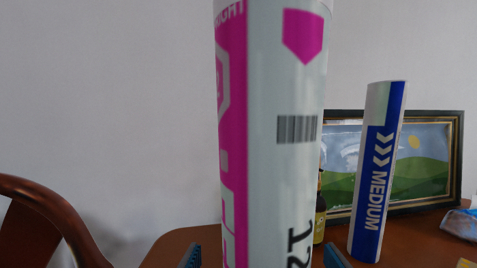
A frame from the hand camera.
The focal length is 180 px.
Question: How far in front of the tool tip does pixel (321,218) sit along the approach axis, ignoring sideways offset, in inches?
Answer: About 11.9 inches.

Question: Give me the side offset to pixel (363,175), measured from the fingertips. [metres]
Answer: 0.241 metres to the right, approximately.

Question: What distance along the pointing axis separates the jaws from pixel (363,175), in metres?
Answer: Roughly 0.266 metres.

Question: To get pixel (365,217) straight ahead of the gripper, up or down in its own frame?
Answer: To aim directly at pixel (365,217), the end effector must shift, in its own frame, down.

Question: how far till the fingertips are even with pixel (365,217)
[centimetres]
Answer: Around 25.9 centimetres to go.

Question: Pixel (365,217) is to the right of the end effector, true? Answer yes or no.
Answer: Yes

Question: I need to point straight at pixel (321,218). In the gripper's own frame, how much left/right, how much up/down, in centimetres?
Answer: It's 17.1 centimetres to the right and 12.5 centimetres down.

